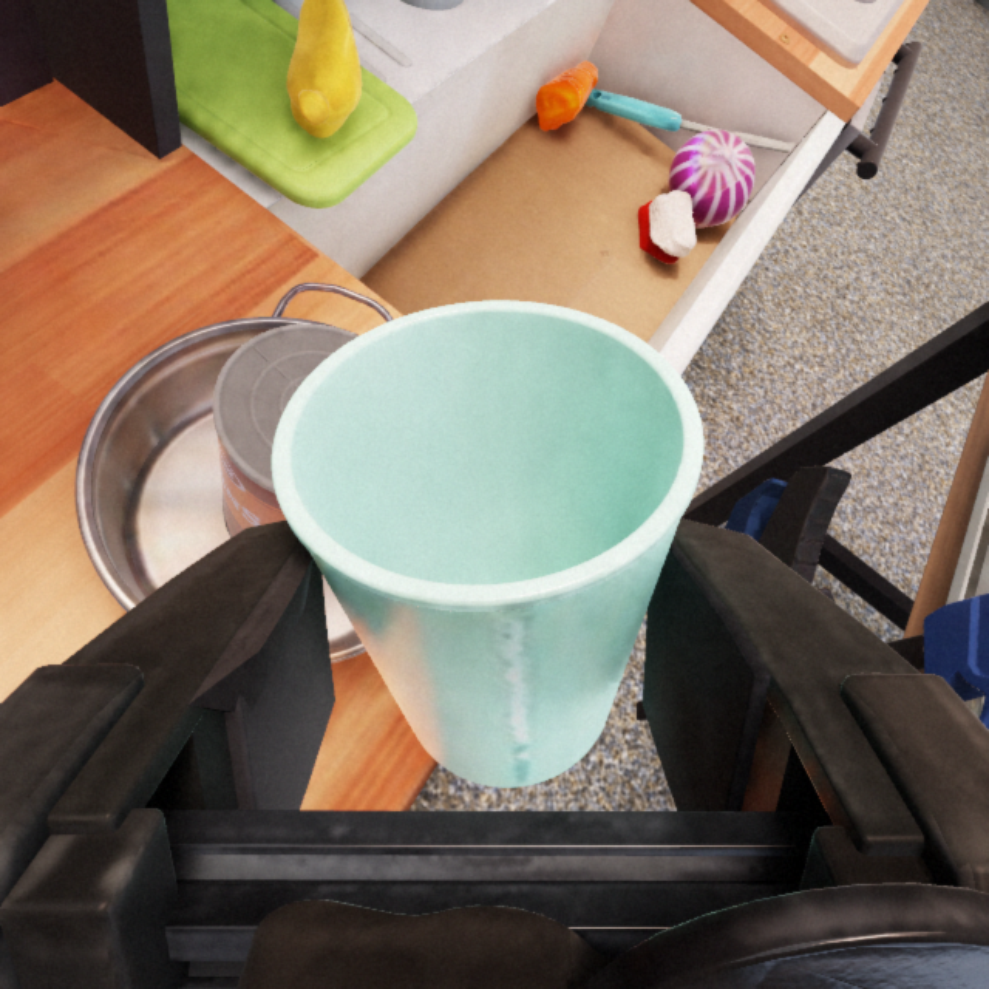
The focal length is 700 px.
[request] What lateral correction lines the TCP up with the yellow toy banana in mm? Say it as you would aloud.
[reply] Left: fifty-five millimetres
[request] Are the gripper fingertips closer than 700 millimetres to the orange toy carrot?
[reply] Yes
[request] Should the gripper go up or down in the onboard camera view so it's aimed squarely at the yellow toy banana?
[reply] Up
